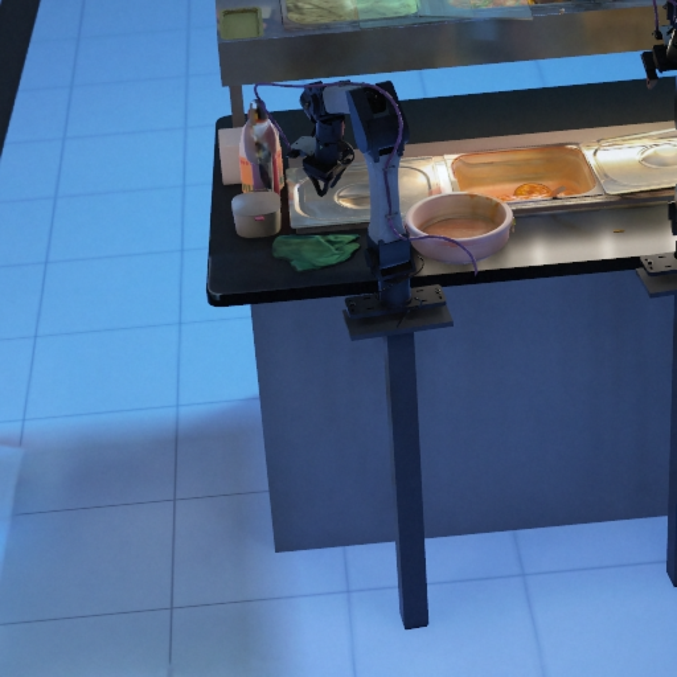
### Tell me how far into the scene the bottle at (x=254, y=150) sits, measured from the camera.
4.40 metres.

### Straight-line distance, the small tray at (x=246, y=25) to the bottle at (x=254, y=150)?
0.27 metres.

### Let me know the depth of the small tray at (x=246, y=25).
4.36 metres.

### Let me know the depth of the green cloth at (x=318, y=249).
4.31 metres.

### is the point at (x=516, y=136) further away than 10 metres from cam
No.

